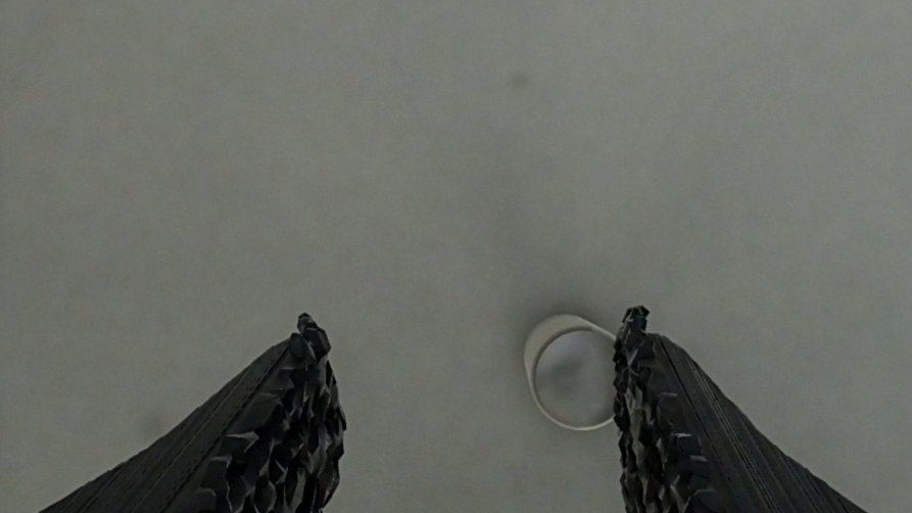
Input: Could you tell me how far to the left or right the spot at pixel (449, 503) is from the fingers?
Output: 9 mm to the left
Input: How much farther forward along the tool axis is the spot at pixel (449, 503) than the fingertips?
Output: 56 mm
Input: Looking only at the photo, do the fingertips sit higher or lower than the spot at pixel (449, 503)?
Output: higher
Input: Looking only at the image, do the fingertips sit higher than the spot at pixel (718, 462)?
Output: yes
